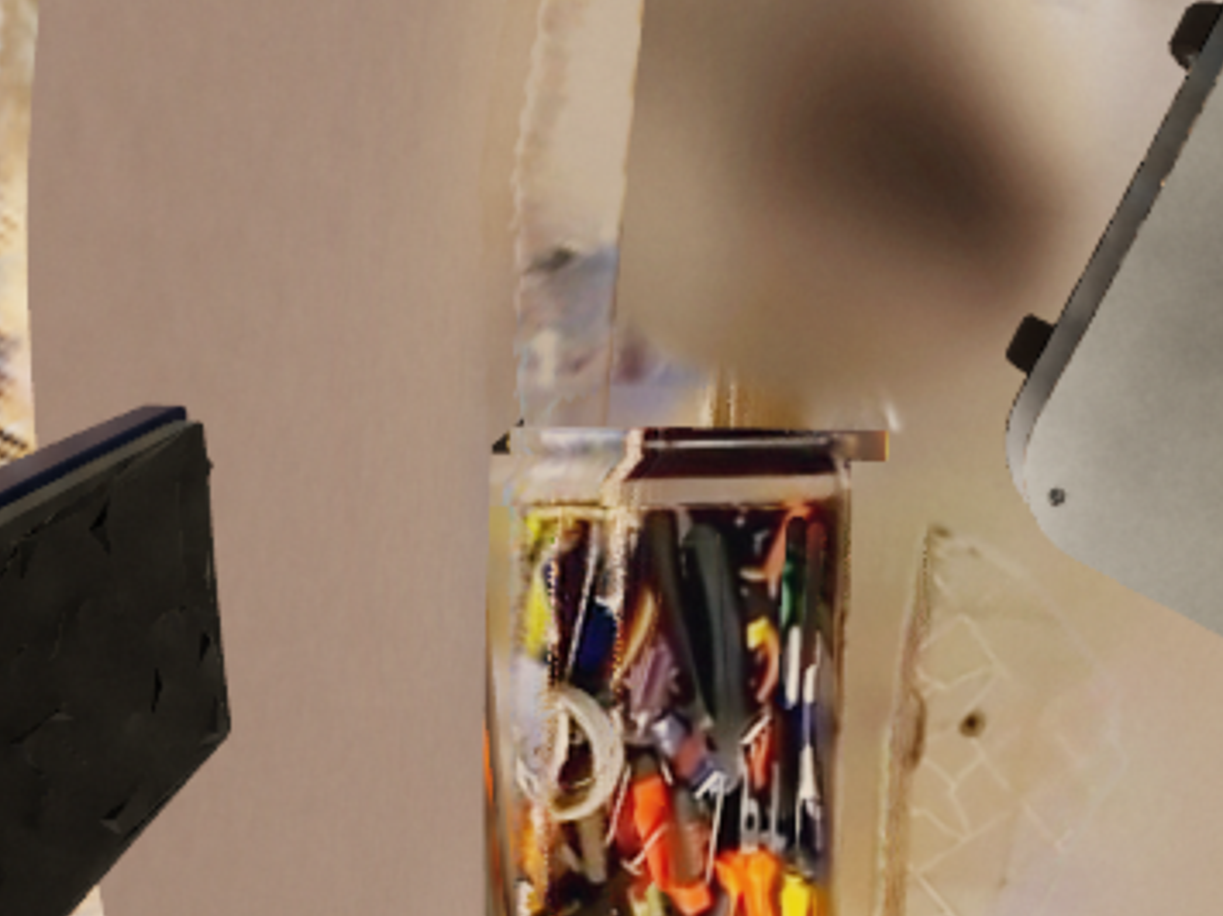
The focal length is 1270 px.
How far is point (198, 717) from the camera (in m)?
0.09
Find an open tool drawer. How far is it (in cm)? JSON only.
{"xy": [614, 538], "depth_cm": 77.8}
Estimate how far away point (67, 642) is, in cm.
6.8
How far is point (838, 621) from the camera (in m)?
0.76
